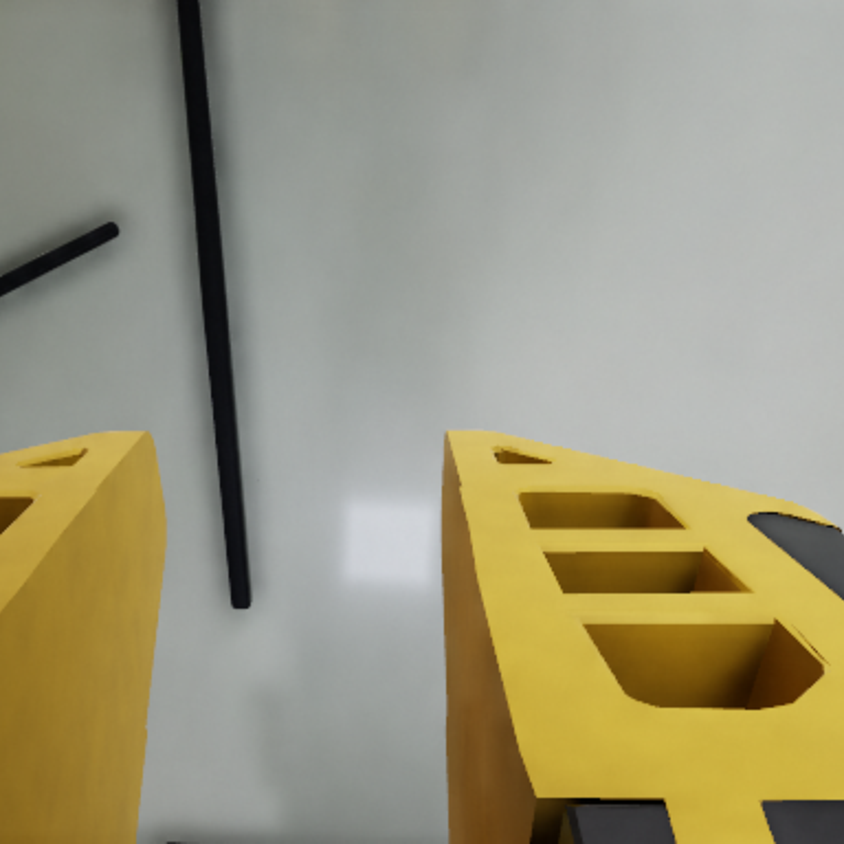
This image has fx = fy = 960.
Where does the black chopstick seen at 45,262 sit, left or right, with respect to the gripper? left
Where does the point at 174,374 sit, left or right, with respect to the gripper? left
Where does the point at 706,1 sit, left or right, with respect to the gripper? right
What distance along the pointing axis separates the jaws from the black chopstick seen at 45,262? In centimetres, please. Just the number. 15.5
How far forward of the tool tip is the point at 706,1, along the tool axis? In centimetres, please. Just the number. 16.4
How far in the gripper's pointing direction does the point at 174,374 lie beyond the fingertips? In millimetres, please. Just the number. 156
